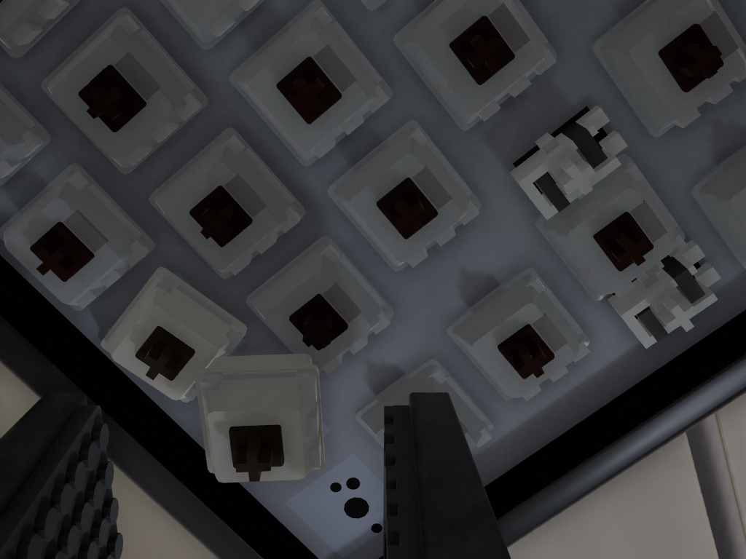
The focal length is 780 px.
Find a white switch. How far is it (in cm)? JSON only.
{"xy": [242, 406], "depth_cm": 9.3}
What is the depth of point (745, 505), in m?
0.14
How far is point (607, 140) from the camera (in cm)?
10.2
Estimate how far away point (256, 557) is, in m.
0.12
